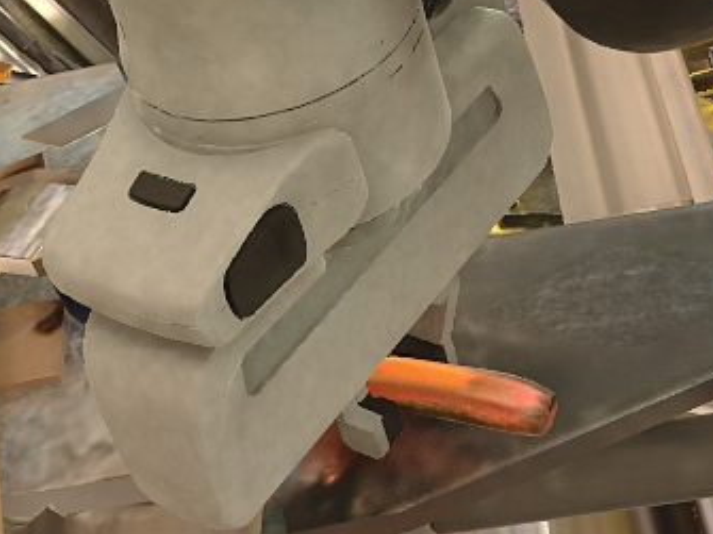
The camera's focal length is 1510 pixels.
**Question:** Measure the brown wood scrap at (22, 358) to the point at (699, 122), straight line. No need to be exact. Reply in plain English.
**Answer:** The direct distance between the brown wood scrap at (22, 358) and the point at (699, 122) works out to 0.40 meters.

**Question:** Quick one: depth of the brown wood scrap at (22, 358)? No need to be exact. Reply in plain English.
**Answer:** The camera is separated from the brown wood scrap at (22, 358) by 0.87 meters.

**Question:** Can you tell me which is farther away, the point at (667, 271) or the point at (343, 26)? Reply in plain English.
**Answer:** Measured from the camera, the farther of the point at (667, 271) and the point at (343, 26) is the point at (667, 271).

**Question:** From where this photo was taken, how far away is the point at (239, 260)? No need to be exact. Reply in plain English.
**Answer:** Along the camera's viewing axis, the point at (239, 260) is 0.41 meters out.

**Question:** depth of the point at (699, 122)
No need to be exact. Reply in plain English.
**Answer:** The point at (699, 122) appears at a camera distance of 0.73 meters.

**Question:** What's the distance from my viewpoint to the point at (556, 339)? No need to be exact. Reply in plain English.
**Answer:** Measured from the camera, the point at (556, 339) is 0.57 meters away.

